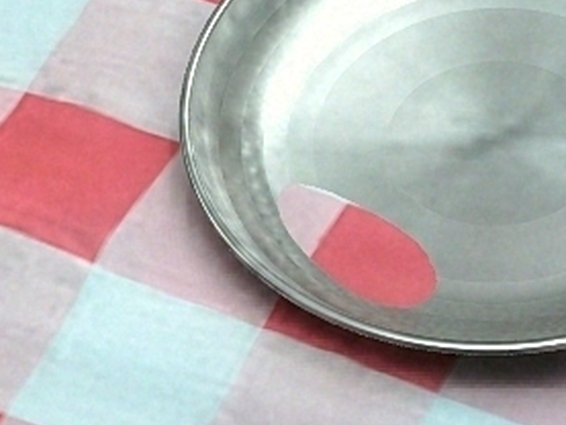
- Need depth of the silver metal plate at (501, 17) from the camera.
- about 85.8 cm
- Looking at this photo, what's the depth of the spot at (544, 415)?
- about 78.4 cm
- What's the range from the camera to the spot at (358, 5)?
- about 86.2 cm
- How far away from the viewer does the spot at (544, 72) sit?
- about 84.7 cm
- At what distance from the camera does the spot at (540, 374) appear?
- about 79.2 cm
